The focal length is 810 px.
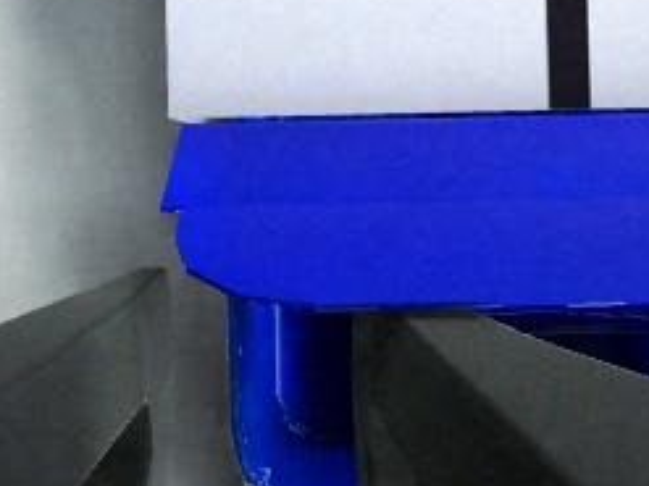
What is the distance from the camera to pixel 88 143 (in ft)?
0.34

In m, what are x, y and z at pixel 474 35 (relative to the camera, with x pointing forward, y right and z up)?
(0.084, 0.015, 0.021)

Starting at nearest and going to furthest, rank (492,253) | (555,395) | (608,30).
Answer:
(555,395)
(492,253)
(608,30)

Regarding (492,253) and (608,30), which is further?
(608,30)

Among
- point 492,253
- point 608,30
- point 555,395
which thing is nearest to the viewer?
point 555,395

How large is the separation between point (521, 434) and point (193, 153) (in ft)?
0.17

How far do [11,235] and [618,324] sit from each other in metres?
0.07

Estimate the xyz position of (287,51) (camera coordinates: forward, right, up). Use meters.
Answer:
(0.083, -0.004, 0.020)

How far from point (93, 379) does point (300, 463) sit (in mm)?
50

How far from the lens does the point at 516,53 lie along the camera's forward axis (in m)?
0.08

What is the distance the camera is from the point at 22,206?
0.10 meters

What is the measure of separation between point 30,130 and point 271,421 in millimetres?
49

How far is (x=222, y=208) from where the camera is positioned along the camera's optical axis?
0.07 meters

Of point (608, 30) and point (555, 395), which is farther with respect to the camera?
point (608, 30)

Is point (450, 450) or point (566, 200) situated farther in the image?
point (566, 200)

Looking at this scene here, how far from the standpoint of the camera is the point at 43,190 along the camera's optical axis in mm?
104

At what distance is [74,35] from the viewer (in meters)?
0.10

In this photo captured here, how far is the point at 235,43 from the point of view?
3.25 inches

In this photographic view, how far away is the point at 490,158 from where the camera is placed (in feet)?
0.25

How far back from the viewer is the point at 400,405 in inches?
2.16

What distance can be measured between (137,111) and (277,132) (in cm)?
3.2

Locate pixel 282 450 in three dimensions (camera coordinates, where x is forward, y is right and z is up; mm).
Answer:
(98, -5, -25)
